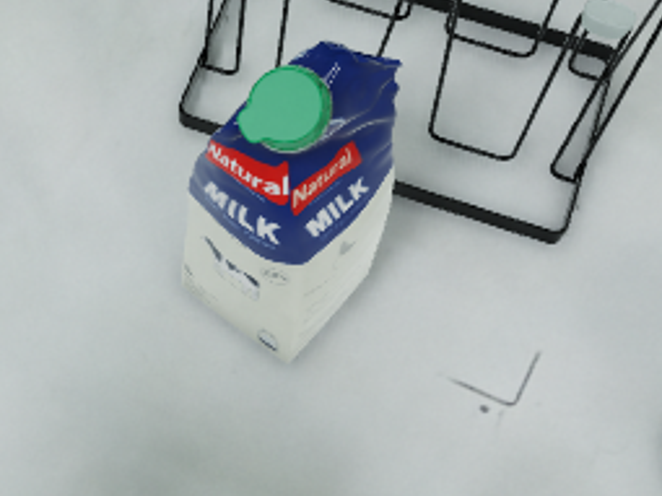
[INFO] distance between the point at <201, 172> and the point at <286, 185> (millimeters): 42
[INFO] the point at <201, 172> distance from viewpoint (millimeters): 589
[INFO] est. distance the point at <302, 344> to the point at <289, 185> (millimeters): 145
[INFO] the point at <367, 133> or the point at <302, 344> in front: point at <367, 133>
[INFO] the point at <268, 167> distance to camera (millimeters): 569
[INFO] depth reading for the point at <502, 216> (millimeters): 743
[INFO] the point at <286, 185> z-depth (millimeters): 576
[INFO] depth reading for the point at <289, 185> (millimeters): 576
